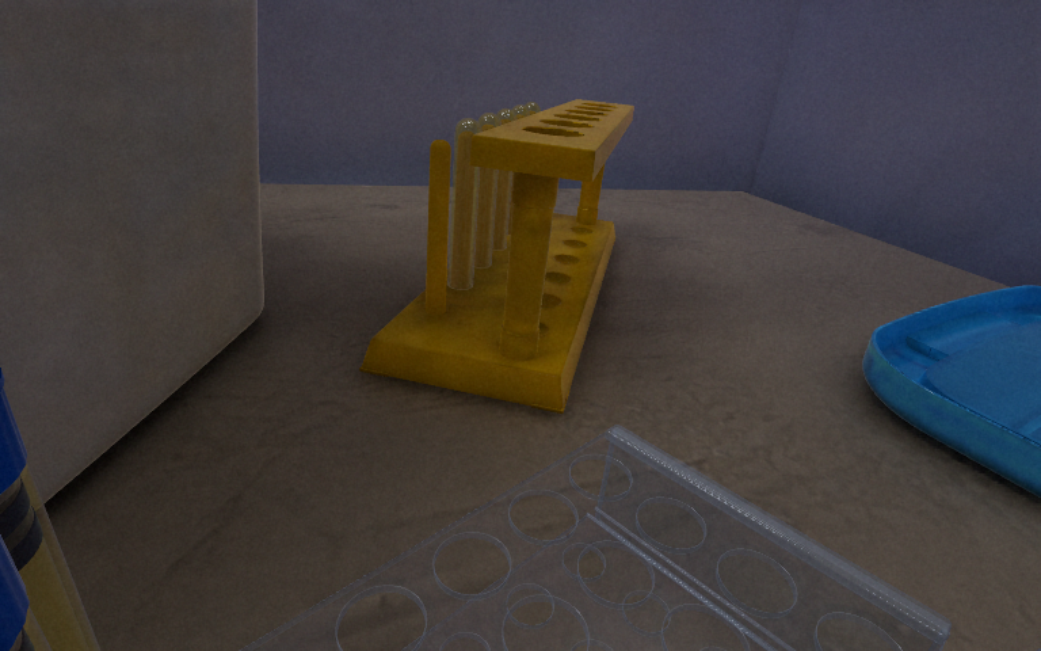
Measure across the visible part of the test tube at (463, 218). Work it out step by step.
Real size ≈ 7.5 cm
Opposite edges: (460, 290), (469, 118)
Size in pixels = √((469 - 460)² + (290 - 118)²) = 172 px
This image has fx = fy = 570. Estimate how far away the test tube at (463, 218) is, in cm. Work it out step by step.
Depth = focal length × real size / size in pixels = 570 × 7.5 / 172 = 24.9 cm
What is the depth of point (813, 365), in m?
0.259
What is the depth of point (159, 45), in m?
0.149
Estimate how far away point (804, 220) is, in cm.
53.0
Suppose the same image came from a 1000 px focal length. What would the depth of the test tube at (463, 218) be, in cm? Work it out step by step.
Depth = focal length × real size / size in pixels = 1000 × 7.5 / 172 = 43.6 cm
